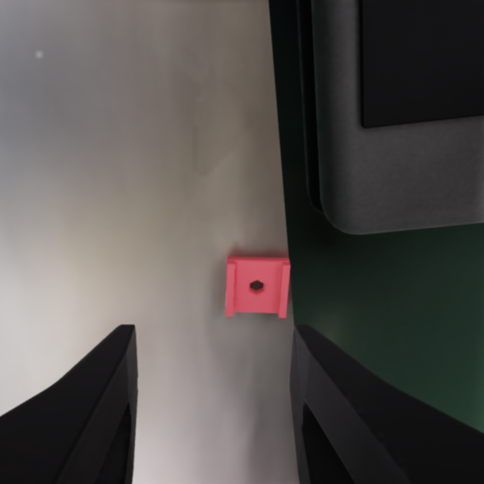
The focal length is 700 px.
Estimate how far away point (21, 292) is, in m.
0.161
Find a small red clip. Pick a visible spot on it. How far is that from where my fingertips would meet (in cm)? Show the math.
Where the fingertips would meet: pixel (214, 352), depth ≈ 12.9 cm
Small red clip: pixel (238, 273), depth ≈ 15.5 cm
Forward = object depth - fingertip depth = 15.5 - 12.9 = 2.6 cm
Right of the fingertips ≈ 0.6 cm
Down from the fingertips ≈ -1.4 cm
Distance = √(forward² + right² + down²) = √(2.6² + 0.6² + (-1.4)²) = 3.0 cm
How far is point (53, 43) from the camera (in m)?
0.135
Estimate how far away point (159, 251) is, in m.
0.155
